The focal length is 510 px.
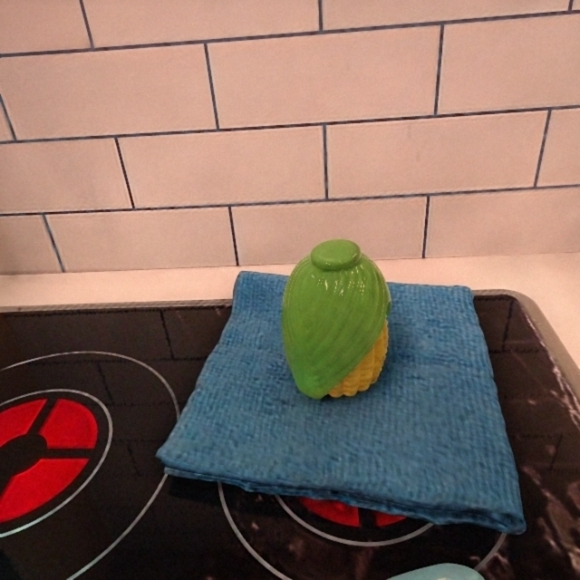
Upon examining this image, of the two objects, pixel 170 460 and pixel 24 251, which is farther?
pixel 24 251

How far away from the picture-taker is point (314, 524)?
0.141m

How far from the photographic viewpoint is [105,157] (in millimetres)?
246

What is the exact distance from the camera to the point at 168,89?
0.227 meters

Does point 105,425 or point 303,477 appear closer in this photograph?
point 303,477

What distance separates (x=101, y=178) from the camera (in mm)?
252

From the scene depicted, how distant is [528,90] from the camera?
22.0 cm

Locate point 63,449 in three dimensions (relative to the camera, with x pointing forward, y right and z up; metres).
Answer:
(0.170, -0.076, -0.054)

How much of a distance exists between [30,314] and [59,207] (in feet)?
0.191

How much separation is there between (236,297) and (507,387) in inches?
4.51

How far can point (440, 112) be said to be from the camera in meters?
0.227

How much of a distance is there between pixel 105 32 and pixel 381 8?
0.116 metres

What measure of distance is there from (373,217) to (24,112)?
0.174m

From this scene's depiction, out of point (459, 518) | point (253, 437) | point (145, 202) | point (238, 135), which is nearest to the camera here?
point (459, 518)

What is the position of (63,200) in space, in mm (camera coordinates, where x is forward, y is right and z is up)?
(259, -116, 46)

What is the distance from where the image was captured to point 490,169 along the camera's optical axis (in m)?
0.240

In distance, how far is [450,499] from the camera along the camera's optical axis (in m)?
0.132

